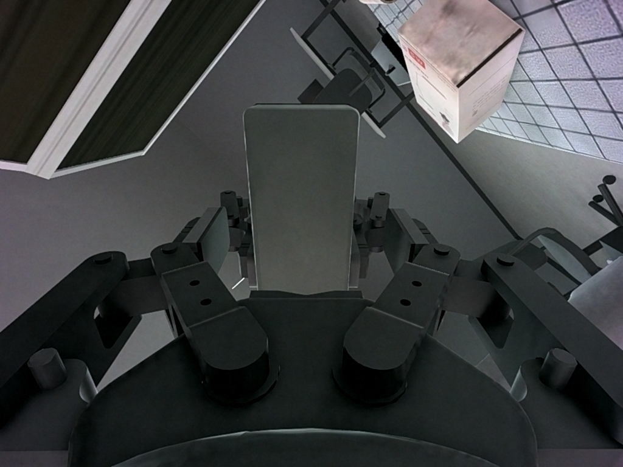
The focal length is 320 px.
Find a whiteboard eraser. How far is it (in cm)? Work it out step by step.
Position in the image: (309, 138)
Edges: (249, 199), (354, 199)
Apparent size = 354 - 249 = 105 px
True size ≈ 4.8 cm
Distance = focal length · true size / apparent size = 320 · 4.8 / 105 = 14.6 cm
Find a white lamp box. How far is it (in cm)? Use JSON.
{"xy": [483, 55], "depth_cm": 32.3}
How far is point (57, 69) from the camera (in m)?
0.858
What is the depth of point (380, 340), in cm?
6.1
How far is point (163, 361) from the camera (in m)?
0.067
